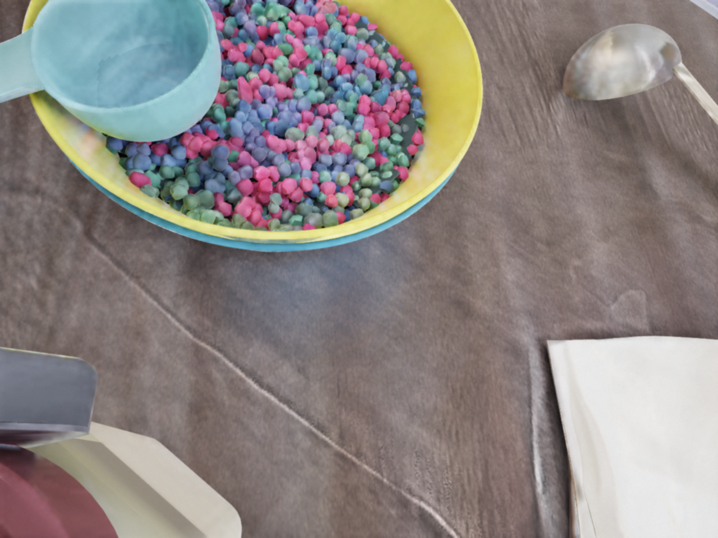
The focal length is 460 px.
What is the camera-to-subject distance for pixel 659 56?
0.264 meters

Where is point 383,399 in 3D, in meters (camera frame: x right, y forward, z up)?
(0.011, 0.210, -0.060)

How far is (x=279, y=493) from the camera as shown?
0.187 meters

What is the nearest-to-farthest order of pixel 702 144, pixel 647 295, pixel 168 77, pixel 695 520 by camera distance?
pixel 168 77
pixel 695 520
pixel 647 295
pixel 702 144

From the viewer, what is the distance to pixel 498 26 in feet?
1.079

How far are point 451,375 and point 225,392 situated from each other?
0.345 feet

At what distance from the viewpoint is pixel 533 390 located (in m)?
0.226

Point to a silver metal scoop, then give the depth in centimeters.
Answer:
[616,59], 26.9 centimeters

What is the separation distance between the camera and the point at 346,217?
0.188m

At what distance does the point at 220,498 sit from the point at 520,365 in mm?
161

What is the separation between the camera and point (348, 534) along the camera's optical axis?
18.6cm

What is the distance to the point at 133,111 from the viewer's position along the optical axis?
144 millimetres

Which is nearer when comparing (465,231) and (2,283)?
(2,283)

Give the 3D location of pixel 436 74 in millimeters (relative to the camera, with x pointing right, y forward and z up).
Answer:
(37, 218, 93)

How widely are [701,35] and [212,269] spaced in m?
0.429

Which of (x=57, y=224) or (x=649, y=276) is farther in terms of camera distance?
(x=649, y=276)

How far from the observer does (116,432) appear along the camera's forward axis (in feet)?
0.297

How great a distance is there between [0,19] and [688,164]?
42.9 cm
